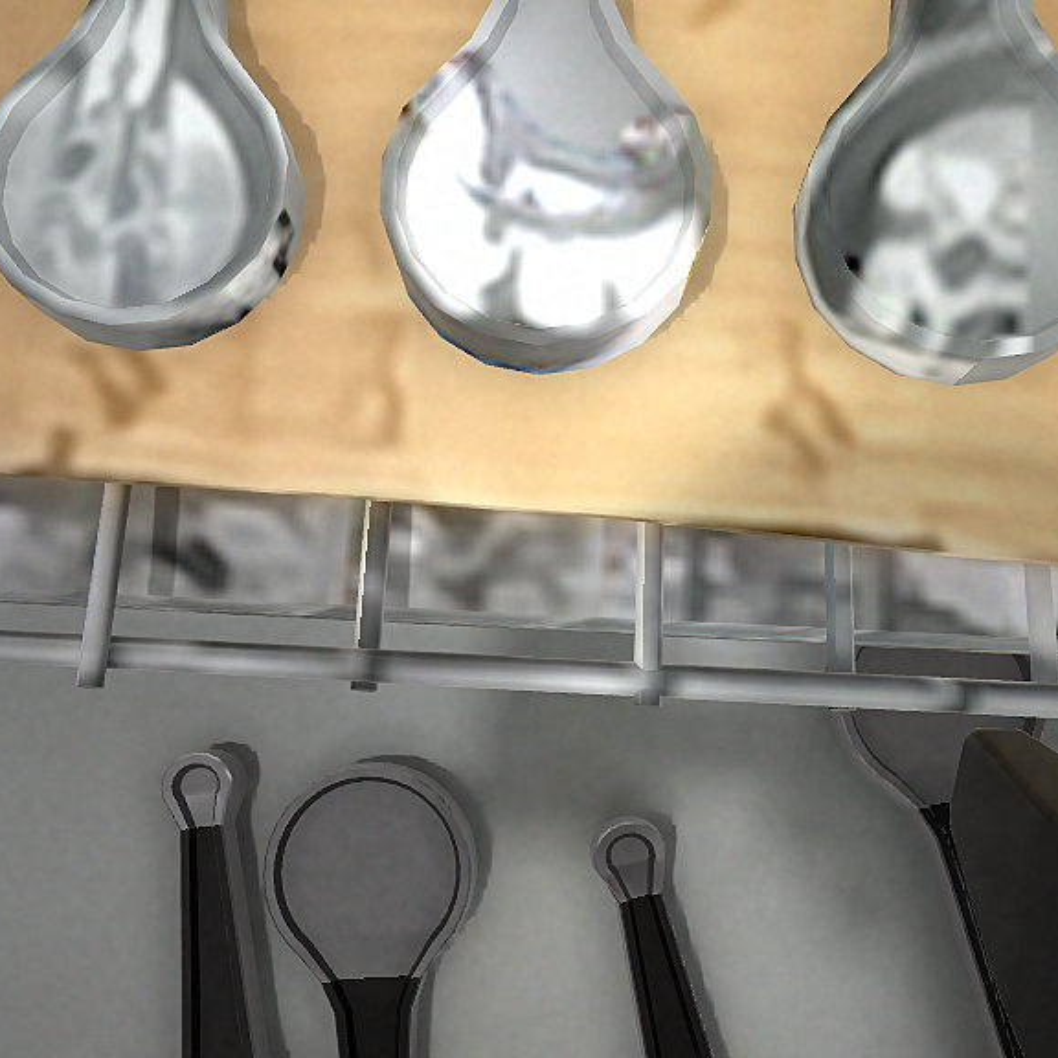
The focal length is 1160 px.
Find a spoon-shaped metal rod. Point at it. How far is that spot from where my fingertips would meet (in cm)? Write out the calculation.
Where the fingertips would meet: at (449, 780), depth: about 10.0 cm
Spoon-shaped metal rod: at (359, 860), depth: about 30.8 cm
Ahead = object depth - fingertip depth = 30.8 - 10.0 = 20.8 cm
Right of the fingertips: about -3.5 cm
Down from the fingertips: about 6.6 cm
Straight-line distance = sqrt(ahead^2 + right^2 + down^2) = sqrt(20.8^2 + (-3.5)^2 + 6.6^2) = 22.1 cm
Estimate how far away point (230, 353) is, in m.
0.208
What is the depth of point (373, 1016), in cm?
30.3
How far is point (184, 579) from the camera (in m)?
0.226
